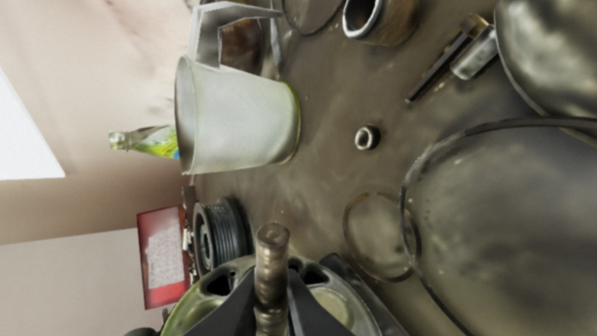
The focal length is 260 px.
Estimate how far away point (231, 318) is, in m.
0.068
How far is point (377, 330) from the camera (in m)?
0.122
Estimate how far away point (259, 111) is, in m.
0.187
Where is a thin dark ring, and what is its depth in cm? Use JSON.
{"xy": [396, 279], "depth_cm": 14.1}
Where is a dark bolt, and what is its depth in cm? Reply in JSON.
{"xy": [466, 35], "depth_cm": 9.8}
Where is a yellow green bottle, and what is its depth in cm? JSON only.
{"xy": [157, 144], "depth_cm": 31.8}
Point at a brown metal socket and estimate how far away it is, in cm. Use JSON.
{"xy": [386, 9], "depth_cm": 10.8}
